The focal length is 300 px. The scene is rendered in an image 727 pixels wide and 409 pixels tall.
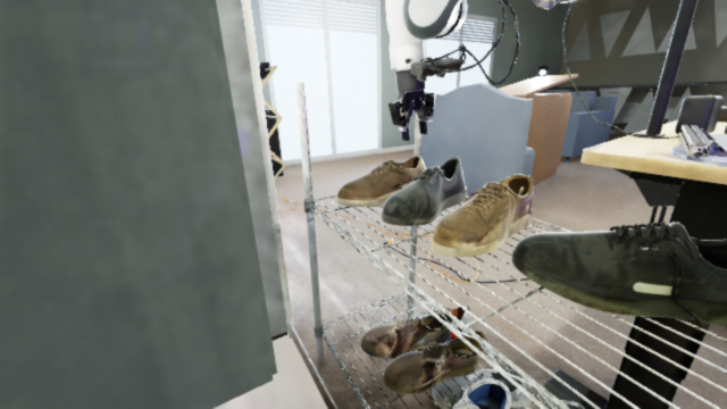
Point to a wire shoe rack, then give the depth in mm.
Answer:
[314, 263], 896 mm

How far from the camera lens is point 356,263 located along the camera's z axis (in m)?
1.645

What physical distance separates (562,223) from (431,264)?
1.110 meters

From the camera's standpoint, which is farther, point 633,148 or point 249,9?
point 249,9

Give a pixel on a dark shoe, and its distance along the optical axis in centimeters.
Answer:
(616,283), 37.7 centimeters

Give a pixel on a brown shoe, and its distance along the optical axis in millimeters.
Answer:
[503, 211], 552 millimeters

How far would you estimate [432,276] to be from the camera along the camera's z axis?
1.501 meters

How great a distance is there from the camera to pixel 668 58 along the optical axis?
726mm

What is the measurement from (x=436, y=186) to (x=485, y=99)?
175.7 cm

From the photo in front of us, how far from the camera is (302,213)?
2381 mm

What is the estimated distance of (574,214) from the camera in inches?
86.58

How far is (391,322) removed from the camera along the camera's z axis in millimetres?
1209

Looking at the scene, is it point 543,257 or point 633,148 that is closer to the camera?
point 543,257

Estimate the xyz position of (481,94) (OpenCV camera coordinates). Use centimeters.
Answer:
(84.2, -78.5, 217.1)

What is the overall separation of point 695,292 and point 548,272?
6.02 inches

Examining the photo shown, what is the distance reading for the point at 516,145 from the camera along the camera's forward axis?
2018 mm

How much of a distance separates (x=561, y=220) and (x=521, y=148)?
583 millimetres

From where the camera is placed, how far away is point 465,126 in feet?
7.695

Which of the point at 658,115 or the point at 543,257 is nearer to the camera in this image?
the point at 543,257

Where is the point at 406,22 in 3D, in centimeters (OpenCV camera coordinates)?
(8.5, -36.6, 60.8)
